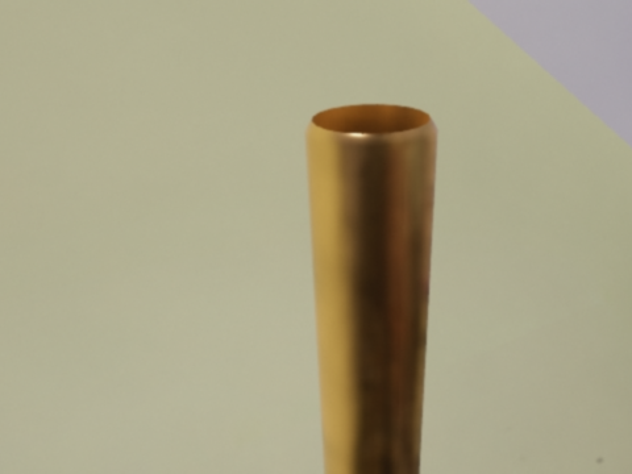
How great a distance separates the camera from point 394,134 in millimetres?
46

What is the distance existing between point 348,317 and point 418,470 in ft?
0.089

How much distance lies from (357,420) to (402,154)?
0.099ft

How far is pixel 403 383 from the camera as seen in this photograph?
0.058m

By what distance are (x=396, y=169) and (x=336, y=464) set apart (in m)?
0.038

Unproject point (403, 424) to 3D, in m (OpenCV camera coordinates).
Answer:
(0.010, 0.021, 0.060)

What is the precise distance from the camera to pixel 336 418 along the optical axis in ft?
0.200

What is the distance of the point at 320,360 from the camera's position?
6.0 cm

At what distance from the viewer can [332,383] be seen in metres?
0.059

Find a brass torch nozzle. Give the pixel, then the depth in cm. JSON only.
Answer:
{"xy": [357, 299], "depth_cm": 5.2}

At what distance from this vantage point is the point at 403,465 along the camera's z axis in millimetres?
63

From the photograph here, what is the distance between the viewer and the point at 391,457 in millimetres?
62

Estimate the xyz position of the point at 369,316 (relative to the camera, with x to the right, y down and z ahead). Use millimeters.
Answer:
(5, 8, 53)

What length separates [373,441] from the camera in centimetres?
6.0
